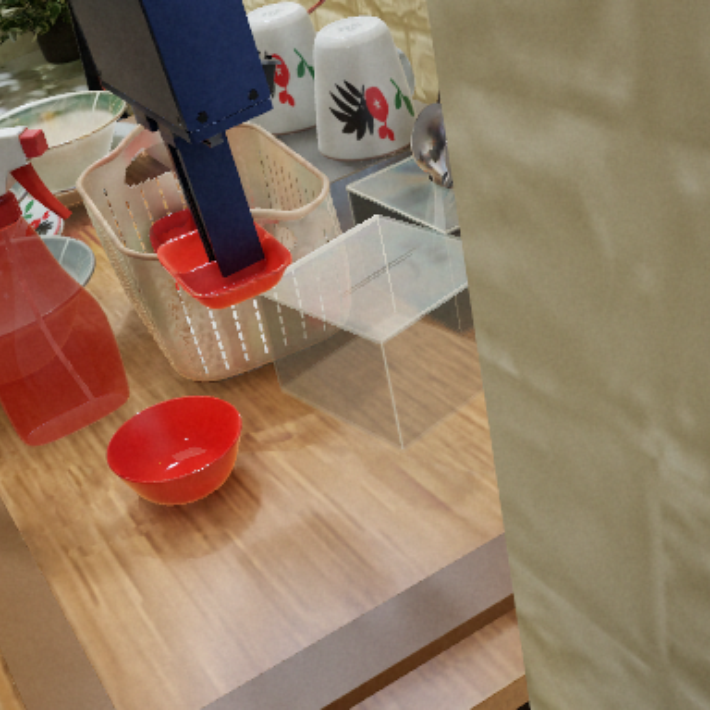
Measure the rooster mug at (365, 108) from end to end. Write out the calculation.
Physical span ≈ 11.0 cm
Edge pixels: (361, 16), (368, 160)
Span in the image = √((368 - 361)² + (160 - 16)²) = 144 px
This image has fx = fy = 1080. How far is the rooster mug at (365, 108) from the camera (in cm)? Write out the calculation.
Depth = focal length · physical span / span in the image = 1080 · 11.0 / 144 = 82.5 cm
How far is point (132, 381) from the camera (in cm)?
81.1
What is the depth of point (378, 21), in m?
0.818
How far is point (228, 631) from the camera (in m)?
0.574
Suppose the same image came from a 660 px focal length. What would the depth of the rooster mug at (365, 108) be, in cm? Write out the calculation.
Depth = focal length · physical span / span in the image = 660 · 11.0 / 144 = 50.4 cm
